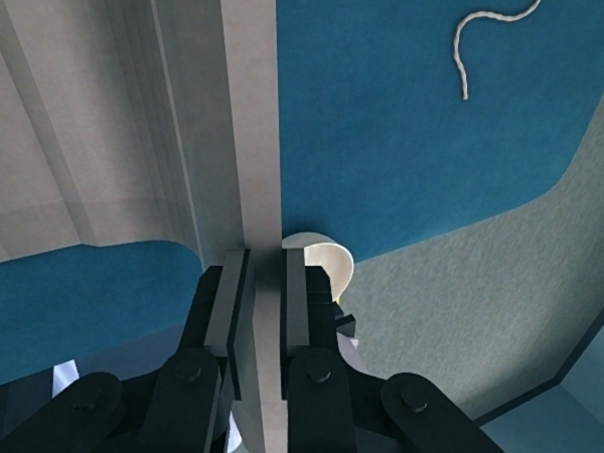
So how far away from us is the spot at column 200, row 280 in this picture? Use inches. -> 4.2 inches
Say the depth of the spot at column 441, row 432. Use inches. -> 2.7 inches
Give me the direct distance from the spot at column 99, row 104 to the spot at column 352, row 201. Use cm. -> 31.0 centimetres
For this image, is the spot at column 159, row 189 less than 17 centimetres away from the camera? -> no
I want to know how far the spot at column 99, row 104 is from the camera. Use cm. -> 29.6 centimetres
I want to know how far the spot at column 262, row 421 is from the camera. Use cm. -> 17.8 centimetres
